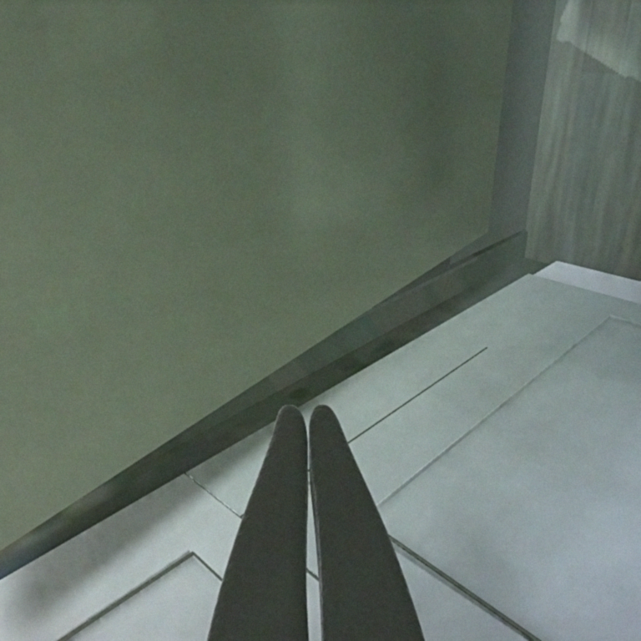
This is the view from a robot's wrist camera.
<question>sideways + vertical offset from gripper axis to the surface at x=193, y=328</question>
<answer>7.4cm left and 8.5cm down</answer>
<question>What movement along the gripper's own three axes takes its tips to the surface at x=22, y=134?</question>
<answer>12.2cm left, 4.1cm up and 14.3cm forward</answer>
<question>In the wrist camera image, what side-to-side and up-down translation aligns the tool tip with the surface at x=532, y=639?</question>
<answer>12.1cm right and 22.6cm down</answer>
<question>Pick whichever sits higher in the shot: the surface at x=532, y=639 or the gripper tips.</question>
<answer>the gripper tips</answer>
